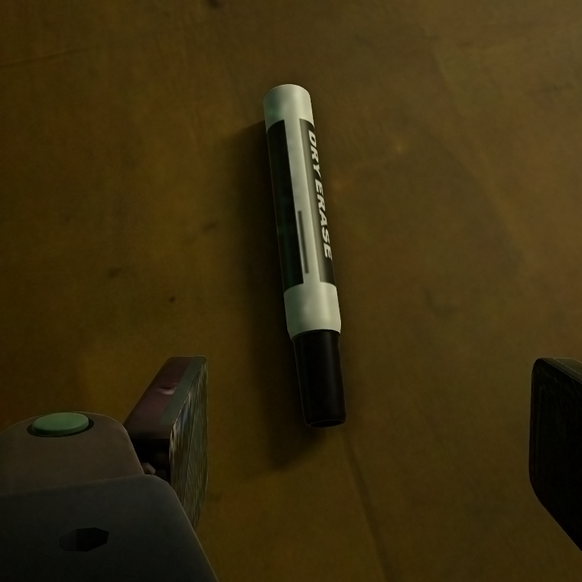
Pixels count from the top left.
How deep is the marker pen near (297,238) relative to the fingertips, in the gripper's pointing direction, in centimeters? Tell me briefly.

I'd say 11 centimetres.

Work out whether, in its camera frame, the gripper shifts up or down to point straight at the marker pen near (297,238). Tell me briefly.

Up, as the camera sees it.

Gripper-to-pixel (542,35) alignment offset, please. Use centimeters. Tell me briefly.

Correction is 9 centimetres to the right and 10 centimetres up.

